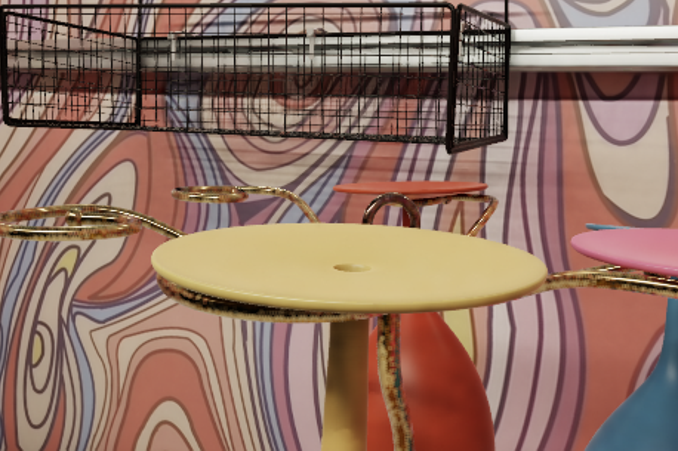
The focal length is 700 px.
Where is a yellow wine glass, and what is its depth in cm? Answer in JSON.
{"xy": [329, 266], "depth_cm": 13.8}
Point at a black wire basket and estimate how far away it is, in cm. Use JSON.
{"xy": [449, 142], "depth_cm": 39.9}
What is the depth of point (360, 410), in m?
0.137
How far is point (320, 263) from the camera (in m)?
0.139
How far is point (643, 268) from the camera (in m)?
0.150
